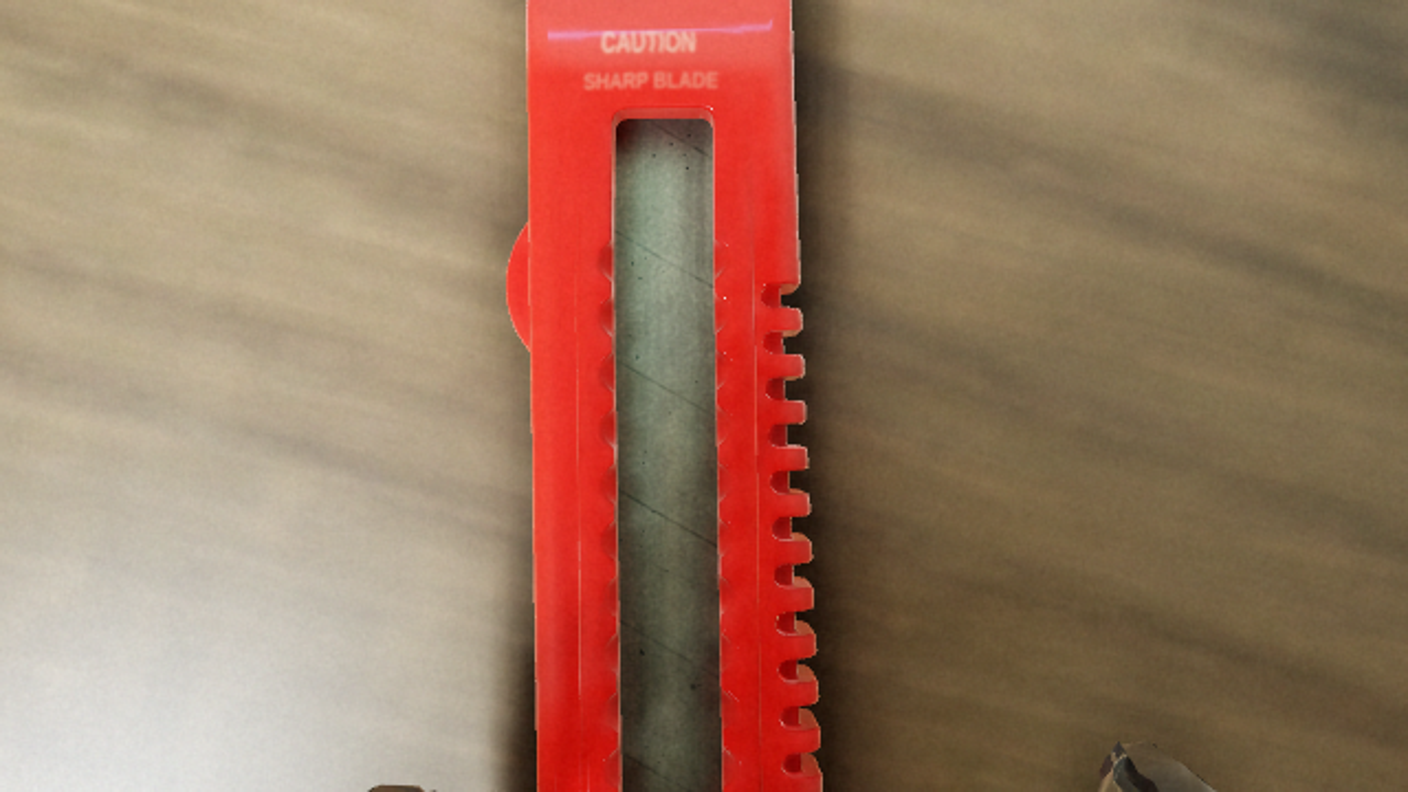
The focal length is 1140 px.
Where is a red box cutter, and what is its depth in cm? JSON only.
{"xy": [641, 621], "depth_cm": 10.0}
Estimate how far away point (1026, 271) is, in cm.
10.8
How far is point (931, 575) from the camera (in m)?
0.107
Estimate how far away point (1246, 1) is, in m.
0.109
